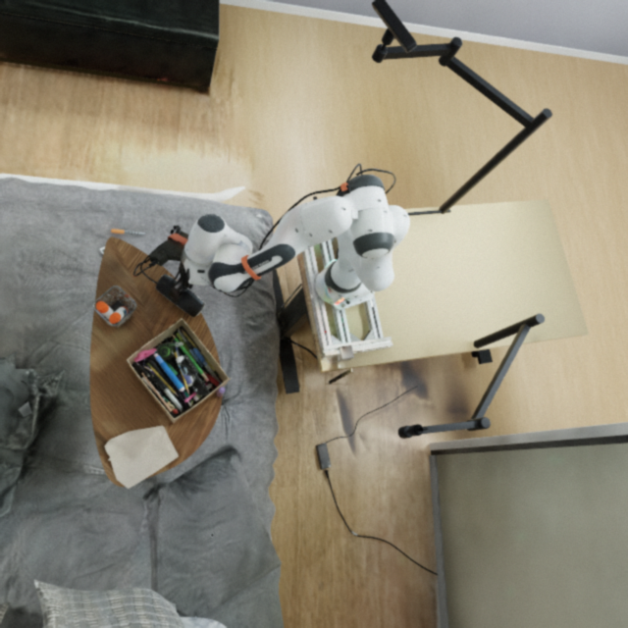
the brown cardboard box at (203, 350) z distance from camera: 1.76 m
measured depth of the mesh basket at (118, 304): 1.80 m
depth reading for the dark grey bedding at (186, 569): 2.04 m
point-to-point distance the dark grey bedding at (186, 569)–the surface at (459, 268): 1.55 m
